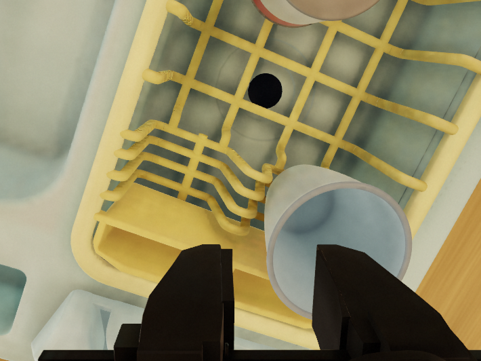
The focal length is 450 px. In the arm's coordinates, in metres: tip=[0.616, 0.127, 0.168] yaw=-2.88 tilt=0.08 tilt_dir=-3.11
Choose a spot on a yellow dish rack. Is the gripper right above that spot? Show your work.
Yellow dish rack: at (129, 241)
Where the gripper would land: (230, 175)
Error right in the image ≈ -0.049 m
Error up in the image ≈ -0.017 m
Image right, in the arm's axes = (cos(yaw), sin(yaw)) = (cos(-2.88), sin(-2.88)) = (-0.966, -0.259)
Image up, in the arm's axes = (-sin(yaw), cos(yaw)) = (0.259, -0.966)
Move = error right × image right + error up × image up = -0.049 × (-0.966, -0.259) + (-0.017) × (0.259, -0.966) = (0.043, 0.029) m
New position = tip + move = (0.616, 0.127) + (0.043, 0.029) = (0.659, 0.156) m
Length of the move = √(0.043² + 0.029²) = 0.052 m
Lined up (within 0.02 m)? 0.052 ≥ 0.02, so no
